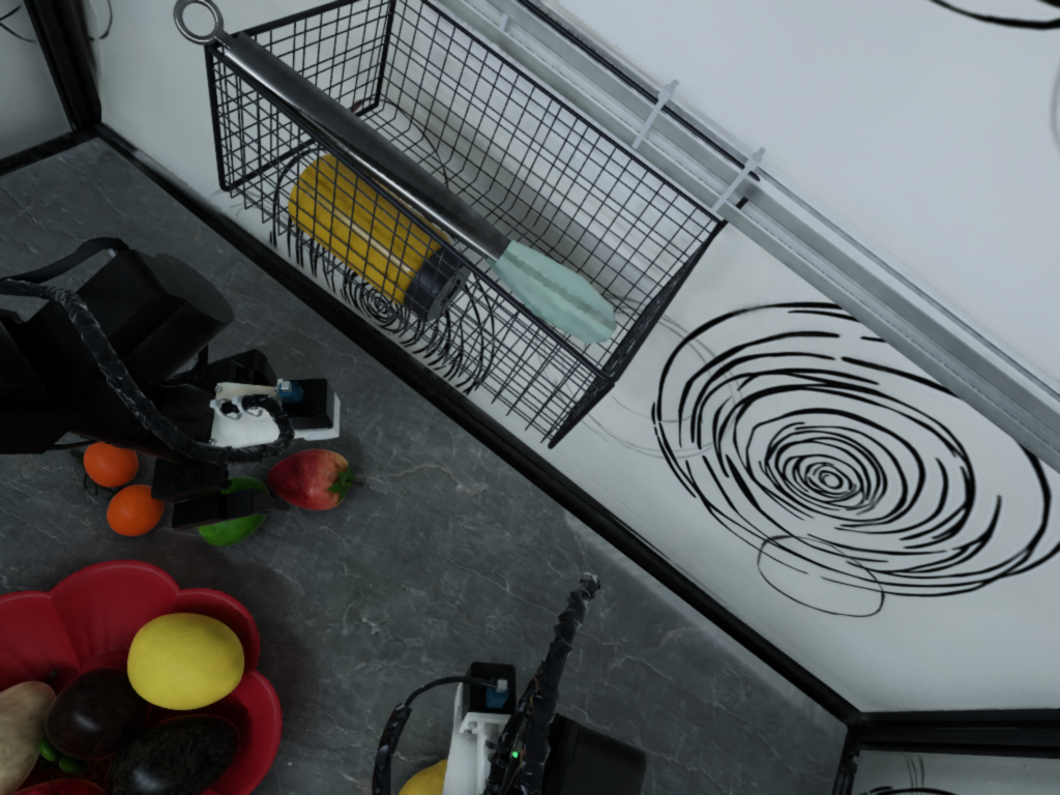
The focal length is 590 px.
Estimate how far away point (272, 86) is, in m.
0.30
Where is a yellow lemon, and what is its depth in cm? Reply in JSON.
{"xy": [202, 655], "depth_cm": 42.5}
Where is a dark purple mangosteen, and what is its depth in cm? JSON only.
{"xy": [99, 717], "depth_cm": 40.7}
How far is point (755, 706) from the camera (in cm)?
64.4
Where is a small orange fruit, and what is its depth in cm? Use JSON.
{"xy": [106, 464], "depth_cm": 50.5}
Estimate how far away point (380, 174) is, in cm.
31.7
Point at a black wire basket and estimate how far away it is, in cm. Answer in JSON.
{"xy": [602, 377], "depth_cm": 28.9}
